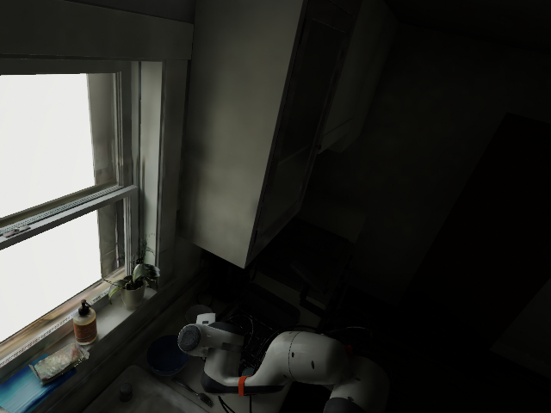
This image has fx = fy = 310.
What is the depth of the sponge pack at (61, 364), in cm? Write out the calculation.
Physical size ≈ 7.0 cm
Endpoints: (55, 352), (65, 372)
Size in the image = √((65 - 55)² + (372 - 352)²) = 22 px
Depth = focal length · physical size / size in the image = 310 · 7.0 / 22 = 98.6 cm
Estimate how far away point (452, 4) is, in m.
1.311
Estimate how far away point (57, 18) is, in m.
0.587
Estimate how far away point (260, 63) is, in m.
0.898
